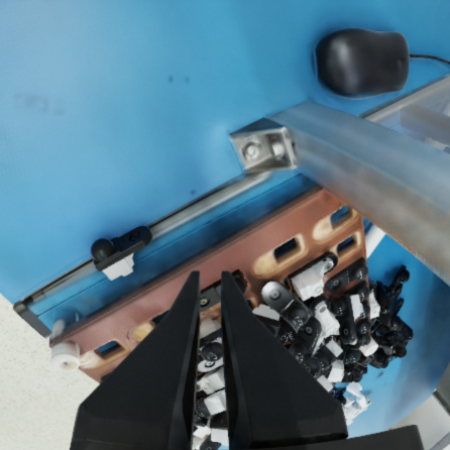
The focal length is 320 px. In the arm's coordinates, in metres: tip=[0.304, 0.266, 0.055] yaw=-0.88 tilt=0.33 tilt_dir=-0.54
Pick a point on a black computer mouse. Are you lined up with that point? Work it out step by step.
Black computer mouse: at (359, 49)
Where the gripper would land: (152, 165)
Gap right in the image: about 0.162 m
Gap up in the image: about 0.098 m
Image right, in the arm's axes = (cos(yaw), sin(yaw)) = (cos(-0.88), sin(-0.88)) = (0.637, -0.771)
Image up, in the arm's axes = (-sin(yaw), cos(yaw)) = (0.771, 0.637)
Move = gap right * image right + gap up * image up = 0.162 * (0.637, -0.771) + 0.098 * (0.771, 0.637) = (0.179, -0.062) m
New position = tip + move = (0.304, 0.266) + (0.179, -0.062) = (0.483, 0.204) m
Distance to move = sqrt(0.179^2 + (-0.062)^2) = 0.189 m
Lined up (within 0.02 m)? 0.189 >= 0.02, so no
